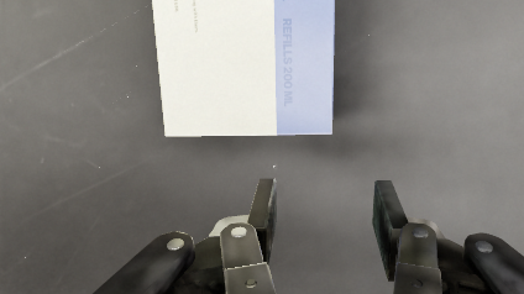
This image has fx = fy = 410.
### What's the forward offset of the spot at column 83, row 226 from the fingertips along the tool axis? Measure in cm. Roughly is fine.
4 cm in the pointing direction.

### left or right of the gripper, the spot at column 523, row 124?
Right, no doubt.

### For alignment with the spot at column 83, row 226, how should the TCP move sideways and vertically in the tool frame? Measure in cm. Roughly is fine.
13 cm to the left and 4 cm down to line up with the spot at column 83, row 226.

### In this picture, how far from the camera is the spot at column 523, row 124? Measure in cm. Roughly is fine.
It's roughly 22 cm from the lens.

